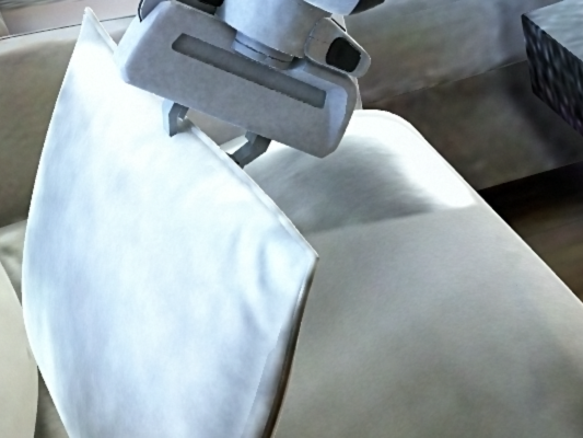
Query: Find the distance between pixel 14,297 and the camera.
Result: About 2.0 m
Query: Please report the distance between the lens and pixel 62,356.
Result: About 1.5 m
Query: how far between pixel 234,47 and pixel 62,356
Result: About 0.3 m
